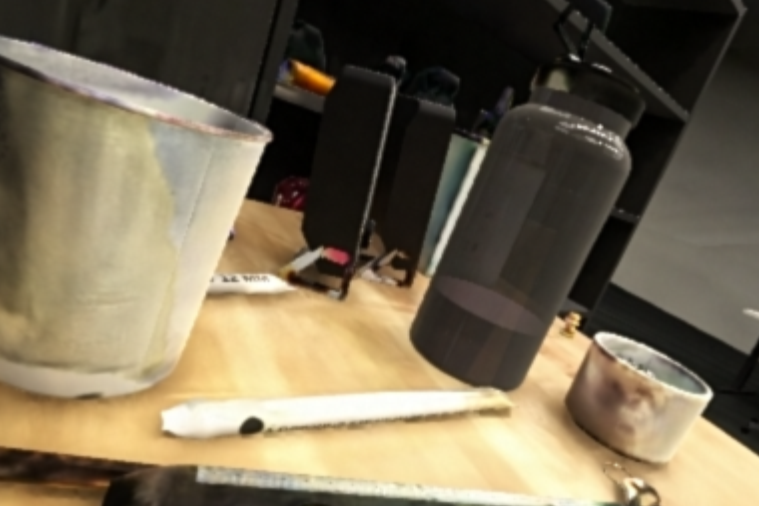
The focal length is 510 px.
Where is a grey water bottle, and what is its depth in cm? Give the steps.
Location: (486, 301)
Edges: (450, 375), (588, 100)
Size in the image = √((588 − 450)² + (375 − 100)²) = 308 px
Physical size ≈ 18.9 cm
Distance = focal length × physical size / size in the image = 510 × 18.9 / 308 = 31.3 cm
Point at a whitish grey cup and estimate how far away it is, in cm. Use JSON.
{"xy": [158, 167], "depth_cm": 16.8}
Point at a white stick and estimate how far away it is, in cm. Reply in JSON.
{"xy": [188, 419], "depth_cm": 20.2}
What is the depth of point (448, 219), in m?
0.54
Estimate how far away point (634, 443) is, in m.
0.32
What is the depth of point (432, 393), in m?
0.29
